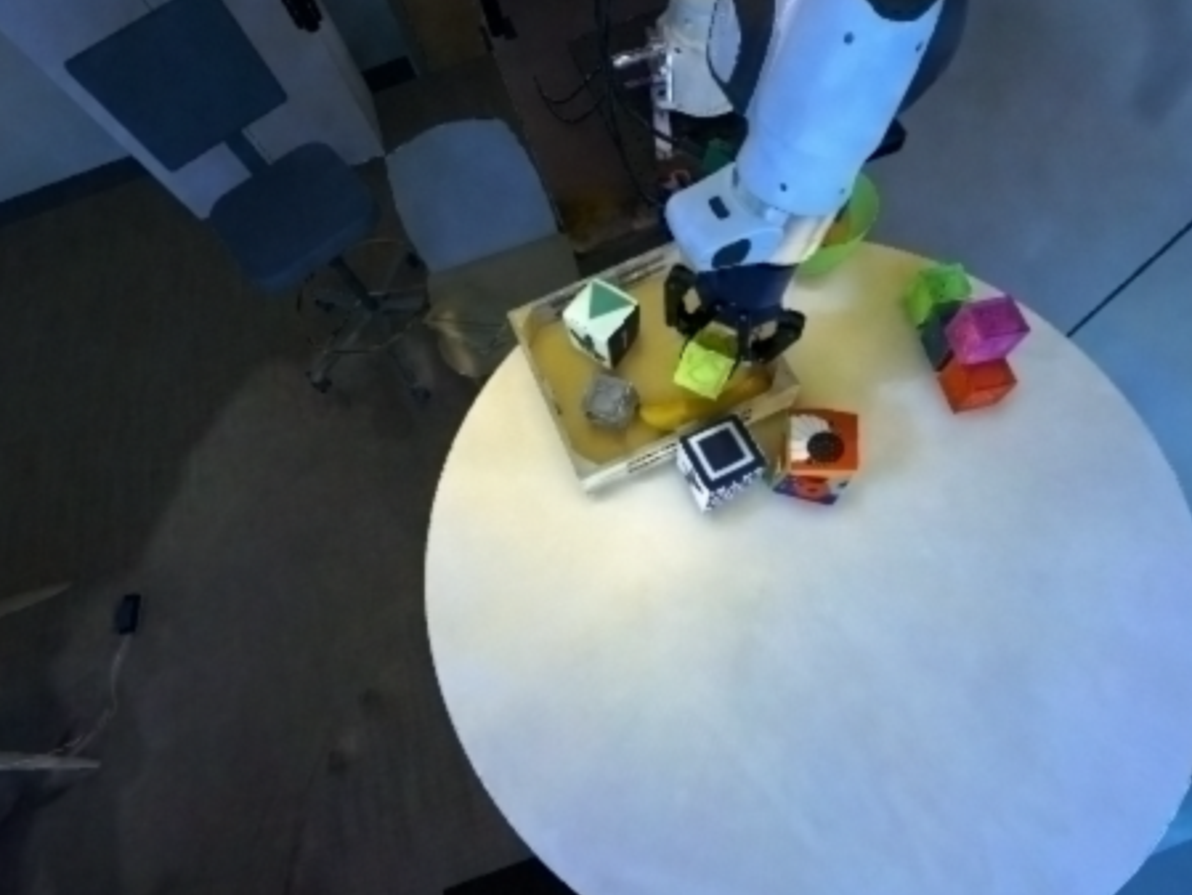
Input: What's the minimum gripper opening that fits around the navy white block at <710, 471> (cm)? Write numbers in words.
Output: nine centimetres
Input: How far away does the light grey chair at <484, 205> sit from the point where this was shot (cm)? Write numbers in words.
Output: one hundred fifty-seven centimetres
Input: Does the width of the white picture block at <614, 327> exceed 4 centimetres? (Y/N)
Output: Y
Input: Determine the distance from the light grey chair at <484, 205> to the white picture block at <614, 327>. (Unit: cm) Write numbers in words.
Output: one hundred thirteen centimetres
